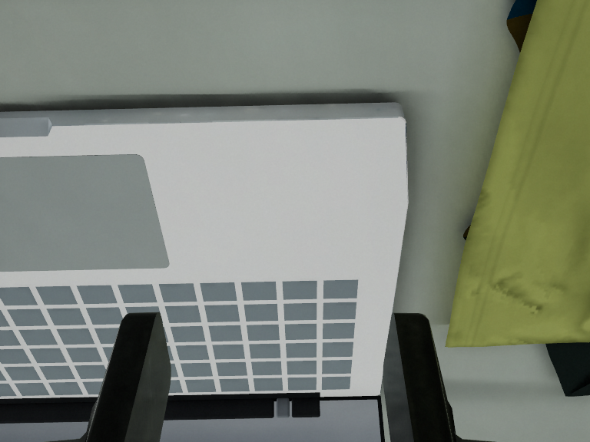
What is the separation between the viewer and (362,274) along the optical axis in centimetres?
34.1

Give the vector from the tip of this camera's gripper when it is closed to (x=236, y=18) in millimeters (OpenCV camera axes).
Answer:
(-21, -112, 128)

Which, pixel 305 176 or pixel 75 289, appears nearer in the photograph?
pixel 305 176

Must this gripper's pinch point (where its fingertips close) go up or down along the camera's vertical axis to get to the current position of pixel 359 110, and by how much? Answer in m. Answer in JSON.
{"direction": "up", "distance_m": 0.076}

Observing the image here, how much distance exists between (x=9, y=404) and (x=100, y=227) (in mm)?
211

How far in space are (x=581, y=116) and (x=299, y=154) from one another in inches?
5.13

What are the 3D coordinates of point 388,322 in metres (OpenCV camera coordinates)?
(0.060, 0.066, 0.372)

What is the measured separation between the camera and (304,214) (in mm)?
308

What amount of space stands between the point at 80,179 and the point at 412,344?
228mm

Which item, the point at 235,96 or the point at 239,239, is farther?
the point at 239,239

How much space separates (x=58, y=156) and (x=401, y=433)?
0.763ft

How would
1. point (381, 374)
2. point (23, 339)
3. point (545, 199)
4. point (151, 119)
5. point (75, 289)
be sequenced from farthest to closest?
point (381, 374), point (23, 339), point (75, 289), point (545, 199), point (151, 119)

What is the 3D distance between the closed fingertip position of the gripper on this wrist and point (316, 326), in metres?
0.254

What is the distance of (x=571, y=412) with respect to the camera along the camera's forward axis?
48.0cm

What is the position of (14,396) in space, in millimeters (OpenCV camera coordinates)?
(-207, 130, 427)

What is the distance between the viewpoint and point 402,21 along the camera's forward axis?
253 mm

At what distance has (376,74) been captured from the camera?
10.64 inches

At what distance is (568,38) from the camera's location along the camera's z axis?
0.240 metres

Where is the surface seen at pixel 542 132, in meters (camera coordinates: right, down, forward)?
(0.115, -0.041, 0.269)

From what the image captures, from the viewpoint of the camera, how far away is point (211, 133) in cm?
27.3

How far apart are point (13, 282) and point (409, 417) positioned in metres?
0.308

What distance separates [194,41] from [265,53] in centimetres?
3.2

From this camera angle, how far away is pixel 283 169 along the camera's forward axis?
0.288 metres

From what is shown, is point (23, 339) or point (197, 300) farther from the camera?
point (23, 339)

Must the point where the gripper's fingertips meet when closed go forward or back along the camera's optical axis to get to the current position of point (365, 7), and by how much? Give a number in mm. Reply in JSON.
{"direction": "forward", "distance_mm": 125}

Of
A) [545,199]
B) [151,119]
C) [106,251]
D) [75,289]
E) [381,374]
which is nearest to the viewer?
[151,119]

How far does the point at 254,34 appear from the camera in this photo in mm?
256
